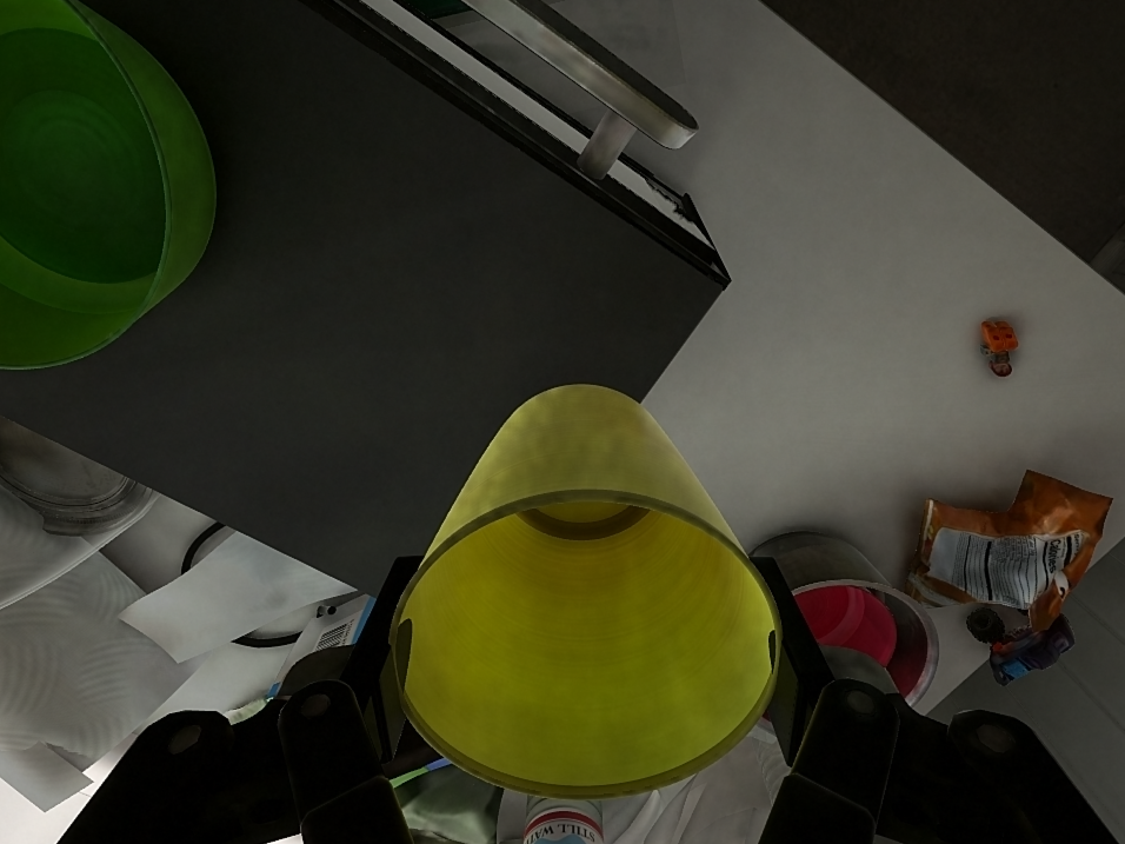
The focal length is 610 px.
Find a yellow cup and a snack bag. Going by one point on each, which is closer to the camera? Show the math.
Yellow cup: at (577, 552), depth ≈ 19.8 cm
Snack bag: at (976, 544), depth ≈ 46.5 cm
Comparison: 19.8 < 46.5
Answer: yellow cup
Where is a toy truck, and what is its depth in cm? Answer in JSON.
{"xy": [1012, 659], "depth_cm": 49.8}
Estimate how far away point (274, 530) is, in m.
0.26
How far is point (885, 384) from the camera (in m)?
0.46
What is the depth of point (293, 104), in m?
0.20
